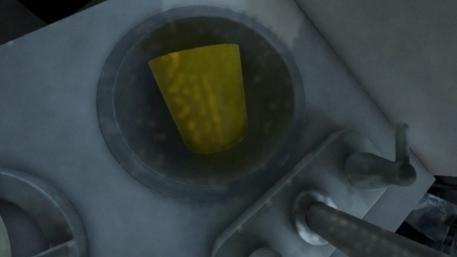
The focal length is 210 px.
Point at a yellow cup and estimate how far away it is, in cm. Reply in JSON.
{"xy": [209, 93], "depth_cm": 15.7}
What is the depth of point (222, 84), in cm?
16.1
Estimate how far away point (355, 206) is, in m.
0.163
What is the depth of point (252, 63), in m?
0.222
